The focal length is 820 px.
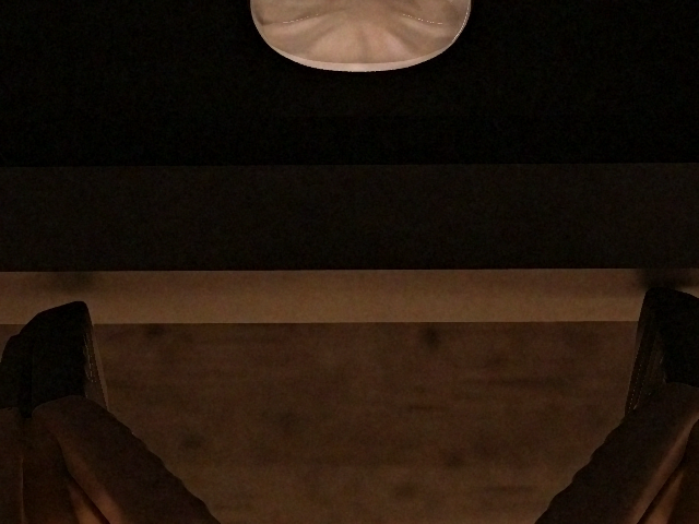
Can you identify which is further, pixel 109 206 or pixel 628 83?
pixel 628 83

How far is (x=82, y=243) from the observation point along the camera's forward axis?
14.4 cm

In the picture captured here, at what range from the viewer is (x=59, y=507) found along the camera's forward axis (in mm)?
137

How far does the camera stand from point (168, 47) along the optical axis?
253 mm

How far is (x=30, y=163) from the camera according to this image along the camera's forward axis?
6.58 inches

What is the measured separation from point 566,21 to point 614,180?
0.410 feet

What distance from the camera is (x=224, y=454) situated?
40.8 cm

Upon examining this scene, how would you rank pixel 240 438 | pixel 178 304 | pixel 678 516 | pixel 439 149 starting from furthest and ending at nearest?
1. pixel 240 438
2. pixel 178 304
3. pixel 439 149
4. pixel 678 516

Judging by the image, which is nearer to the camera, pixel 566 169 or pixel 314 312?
pixel 566 169

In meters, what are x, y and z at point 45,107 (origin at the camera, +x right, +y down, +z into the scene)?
(-0.093, -0.047, 0.250)

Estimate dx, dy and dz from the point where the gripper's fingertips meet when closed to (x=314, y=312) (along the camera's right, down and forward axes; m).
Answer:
(-0.014, 0.004, 0.048)

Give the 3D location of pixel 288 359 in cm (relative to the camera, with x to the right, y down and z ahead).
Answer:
(-3.1, 5.0, 41.4)

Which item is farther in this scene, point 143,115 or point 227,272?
point 143,115

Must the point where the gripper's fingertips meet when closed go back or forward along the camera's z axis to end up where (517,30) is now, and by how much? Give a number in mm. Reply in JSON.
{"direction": "forward", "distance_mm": 63}

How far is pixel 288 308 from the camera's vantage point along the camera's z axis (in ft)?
0.728

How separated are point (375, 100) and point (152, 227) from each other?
0.398 feet

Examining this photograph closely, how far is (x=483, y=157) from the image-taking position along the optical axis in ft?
0.547

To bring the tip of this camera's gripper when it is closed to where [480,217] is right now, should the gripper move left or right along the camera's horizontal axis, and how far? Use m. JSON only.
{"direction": "right", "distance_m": 0.020}

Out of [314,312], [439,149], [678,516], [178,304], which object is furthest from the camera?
[314,312]

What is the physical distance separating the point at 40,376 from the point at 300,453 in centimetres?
27.8

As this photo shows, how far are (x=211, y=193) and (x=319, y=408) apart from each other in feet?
0.916

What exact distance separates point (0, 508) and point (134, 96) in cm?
16.4

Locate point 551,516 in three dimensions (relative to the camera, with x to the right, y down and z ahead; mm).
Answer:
(26, 33, 107)

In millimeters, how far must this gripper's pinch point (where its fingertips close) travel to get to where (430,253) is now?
49

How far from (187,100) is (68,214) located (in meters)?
0.113

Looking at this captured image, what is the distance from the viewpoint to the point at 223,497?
40.5cm

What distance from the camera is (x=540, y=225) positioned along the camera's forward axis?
144mm
